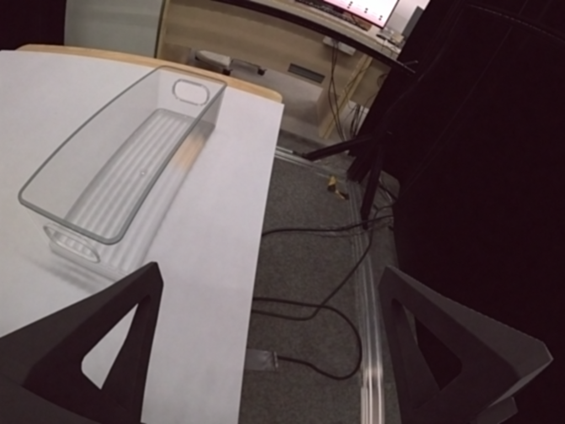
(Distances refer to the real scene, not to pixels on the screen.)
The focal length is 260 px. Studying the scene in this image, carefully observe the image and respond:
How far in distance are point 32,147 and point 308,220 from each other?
1.057 meters

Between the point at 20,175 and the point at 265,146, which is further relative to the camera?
the point at 265,146

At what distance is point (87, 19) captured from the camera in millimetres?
1015

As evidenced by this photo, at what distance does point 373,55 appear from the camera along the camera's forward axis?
3.138 ft

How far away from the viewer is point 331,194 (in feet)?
4.442

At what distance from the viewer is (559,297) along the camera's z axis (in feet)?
1.261

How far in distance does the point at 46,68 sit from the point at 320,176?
128.7cm

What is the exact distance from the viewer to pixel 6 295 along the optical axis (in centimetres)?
12.7

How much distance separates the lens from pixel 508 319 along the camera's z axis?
54.1cm

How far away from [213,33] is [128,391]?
1.608 m

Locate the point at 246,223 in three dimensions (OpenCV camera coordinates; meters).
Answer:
(-0.037, 0.012, 0.270)

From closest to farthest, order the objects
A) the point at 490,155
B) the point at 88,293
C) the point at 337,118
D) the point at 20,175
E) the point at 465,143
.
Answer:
the point at 88,293 → the point at 20,175 → the point at 490,155 → the point at 465,143 → the point at 337,118

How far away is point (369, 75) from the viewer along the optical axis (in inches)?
52.89

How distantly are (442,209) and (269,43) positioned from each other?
121.9 cm

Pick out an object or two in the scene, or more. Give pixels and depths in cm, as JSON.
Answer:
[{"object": "clear plastic bin", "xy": [112, 223], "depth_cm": 20.9}]

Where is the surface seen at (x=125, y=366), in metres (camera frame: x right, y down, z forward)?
(-0.060, 0.059, 0.076)

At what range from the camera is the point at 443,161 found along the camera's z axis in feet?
3.269
